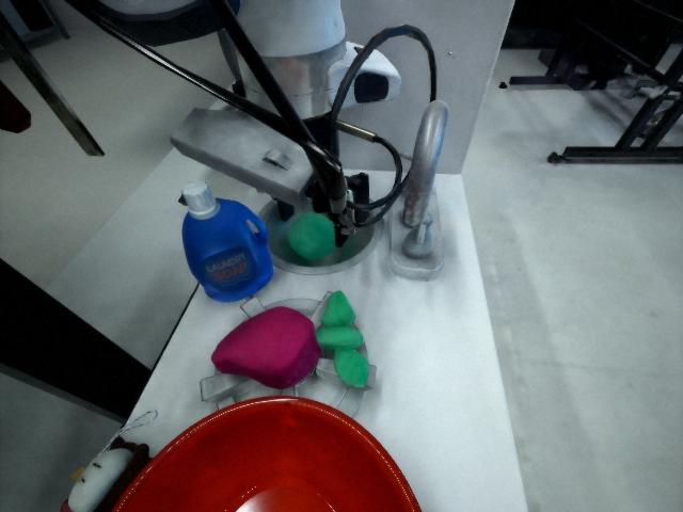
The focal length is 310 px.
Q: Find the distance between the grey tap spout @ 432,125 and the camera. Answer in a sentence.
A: The camera is separated from the grey tap spout @ 432,125 by 0.220 m.
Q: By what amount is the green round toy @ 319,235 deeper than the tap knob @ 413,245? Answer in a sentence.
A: With the tap knob @ 413,245 set to zero depth, the green round toy @ 319,235 sits at 0.078 m.
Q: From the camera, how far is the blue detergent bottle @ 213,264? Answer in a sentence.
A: From where the picture was taken, the blue detergent bottle @ 213,264 is about 0.270 m away.
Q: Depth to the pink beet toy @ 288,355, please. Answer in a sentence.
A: The distance from the camera to the pink beet toy @ 288,355 is 0.220 m.
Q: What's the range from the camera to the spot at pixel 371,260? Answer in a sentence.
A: In camera coordinates, the spot at pixel 371,260 has a depth of 0.348 m.
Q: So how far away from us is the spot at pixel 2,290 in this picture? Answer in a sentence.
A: The camera sees the spot at pixel 2,290 at a depth of 0.324 m.
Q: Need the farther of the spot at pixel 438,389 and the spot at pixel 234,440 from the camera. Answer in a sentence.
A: Depth comparison of the spot at pixel 438,389 and the spot at pixel 234,440: the farther is the spot at pixel 438,389.
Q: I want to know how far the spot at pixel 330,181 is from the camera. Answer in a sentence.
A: The spot at pixel 330,181 is at a depth of 0.179 m.
